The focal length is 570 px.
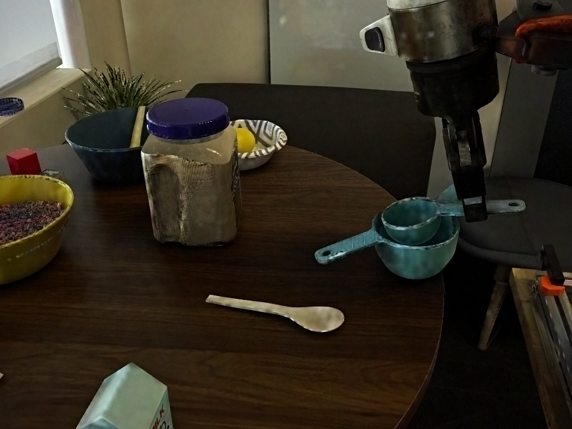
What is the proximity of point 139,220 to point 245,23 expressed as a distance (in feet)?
5.232

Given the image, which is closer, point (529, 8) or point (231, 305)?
point (529, 8)

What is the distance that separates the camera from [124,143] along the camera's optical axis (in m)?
0.926

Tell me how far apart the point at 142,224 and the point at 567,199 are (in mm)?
1810

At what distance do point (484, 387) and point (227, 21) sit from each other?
62.96 inches

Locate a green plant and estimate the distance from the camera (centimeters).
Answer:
[121, 92], 185.5 centimeters

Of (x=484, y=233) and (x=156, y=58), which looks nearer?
(x=484, y=233)

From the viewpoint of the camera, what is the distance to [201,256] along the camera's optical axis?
66.7cm

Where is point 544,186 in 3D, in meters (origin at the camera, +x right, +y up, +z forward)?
(0.981, 0.105, 2.153)

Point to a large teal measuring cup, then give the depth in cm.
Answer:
(416, 268), 58.5 cm

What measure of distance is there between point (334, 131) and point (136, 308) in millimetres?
1484

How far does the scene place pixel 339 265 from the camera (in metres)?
0.645

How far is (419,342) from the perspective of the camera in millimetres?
535

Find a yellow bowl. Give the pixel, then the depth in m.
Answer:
(23, 263), 0.610 m

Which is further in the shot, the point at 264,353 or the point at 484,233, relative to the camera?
the point at 484,233

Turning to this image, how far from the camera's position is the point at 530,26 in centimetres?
45.3

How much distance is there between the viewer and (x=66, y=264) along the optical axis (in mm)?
658

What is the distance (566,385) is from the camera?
0.783 metres

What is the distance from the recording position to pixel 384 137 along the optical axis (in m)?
1.973

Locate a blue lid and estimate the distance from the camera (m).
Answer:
(164, 120), 0.618 m

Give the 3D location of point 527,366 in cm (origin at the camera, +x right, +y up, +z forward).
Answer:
(82.5, -52.1, 194.1)

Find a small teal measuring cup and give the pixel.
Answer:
[422, 225]

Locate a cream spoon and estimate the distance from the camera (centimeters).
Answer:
[318, 317], 56.4 centimeters
